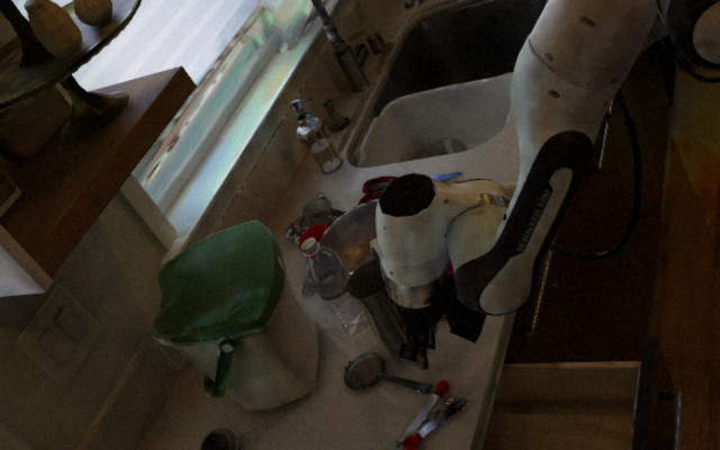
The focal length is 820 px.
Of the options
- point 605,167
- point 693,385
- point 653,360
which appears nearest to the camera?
point 653,360

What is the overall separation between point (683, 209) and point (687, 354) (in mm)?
575

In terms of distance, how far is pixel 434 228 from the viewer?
0.994 m

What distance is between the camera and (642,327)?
213.0 cm

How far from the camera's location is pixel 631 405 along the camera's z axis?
1.257m

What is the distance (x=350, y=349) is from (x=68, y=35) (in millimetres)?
675

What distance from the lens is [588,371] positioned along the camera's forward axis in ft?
4.067

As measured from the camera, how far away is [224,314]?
4.051 ft

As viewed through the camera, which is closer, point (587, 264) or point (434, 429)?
point (434, 429)

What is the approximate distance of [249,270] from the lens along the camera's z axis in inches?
51.04

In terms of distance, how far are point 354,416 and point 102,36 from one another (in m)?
0.667

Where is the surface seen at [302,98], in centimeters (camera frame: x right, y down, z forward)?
(-14.0, -30.7, 199.7)

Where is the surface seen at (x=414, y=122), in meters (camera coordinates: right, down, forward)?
(0.136, -0.257, 2.059)

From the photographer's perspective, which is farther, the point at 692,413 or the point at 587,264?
the point at 692,413

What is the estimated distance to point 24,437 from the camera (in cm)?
127.9

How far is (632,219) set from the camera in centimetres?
104.5

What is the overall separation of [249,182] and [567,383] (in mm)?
832
